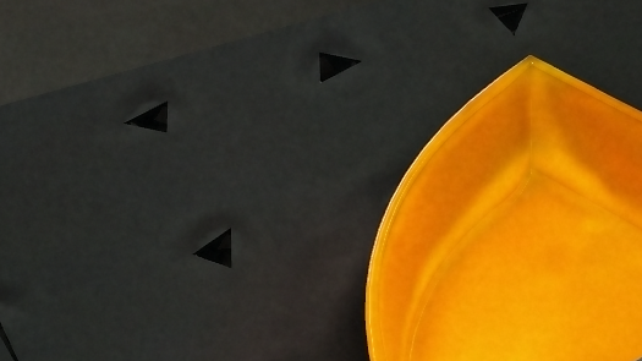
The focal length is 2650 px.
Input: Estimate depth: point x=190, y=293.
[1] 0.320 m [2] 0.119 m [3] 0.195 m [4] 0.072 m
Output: 1
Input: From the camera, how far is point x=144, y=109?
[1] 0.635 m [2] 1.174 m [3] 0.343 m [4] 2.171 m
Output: 3
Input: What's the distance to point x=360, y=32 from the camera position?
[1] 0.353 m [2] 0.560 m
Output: 1
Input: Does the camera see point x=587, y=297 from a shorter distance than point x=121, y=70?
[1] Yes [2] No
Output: 1
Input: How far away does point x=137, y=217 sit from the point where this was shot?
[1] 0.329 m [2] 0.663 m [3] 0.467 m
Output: 1
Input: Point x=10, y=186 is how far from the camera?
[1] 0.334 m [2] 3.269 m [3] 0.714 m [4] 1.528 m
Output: 1
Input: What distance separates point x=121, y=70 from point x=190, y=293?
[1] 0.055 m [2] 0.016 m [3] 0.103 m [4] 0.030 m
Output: 1
